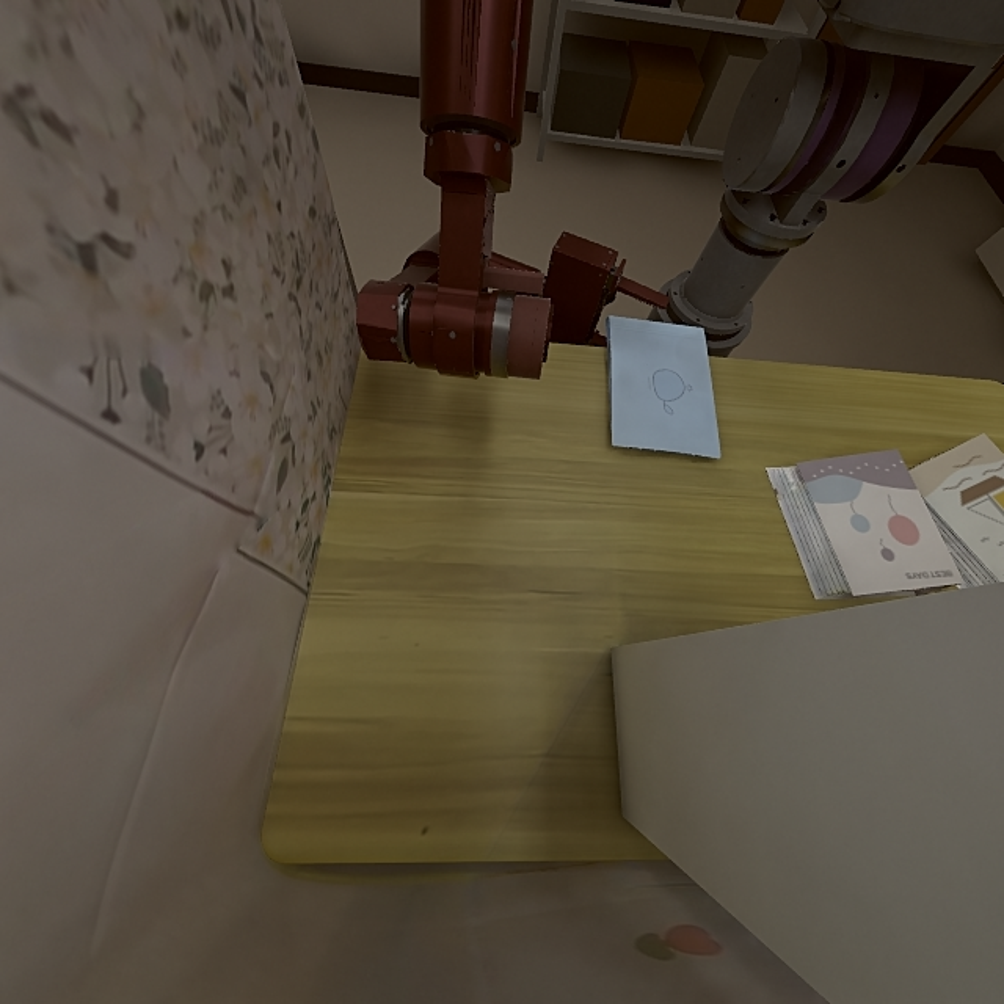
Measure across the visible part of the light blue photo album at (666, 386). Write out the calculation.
Physical size: about 15.0 cm
Endpoints: (608, 389), (711, 384)
Size in the image = sqrt((711 - 608)^2 + (389 - 384)^2) = 103 px
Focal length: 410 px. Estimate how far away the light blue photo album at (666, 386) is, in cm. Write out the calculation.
Distance = focal length * physical size / size in the image = 410 * 15.0 / 103 = 59.7 cm
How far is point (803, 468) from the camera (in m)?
0.527
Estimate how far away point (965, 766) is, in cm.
12.6
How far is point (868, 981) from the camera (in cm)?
15.2
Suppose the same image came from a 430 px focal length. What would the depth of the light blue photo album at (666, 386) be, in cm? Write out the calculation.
Distance = focal length * physical size / size in the image = 430 * 15.0 / 103 = 62.6 cm
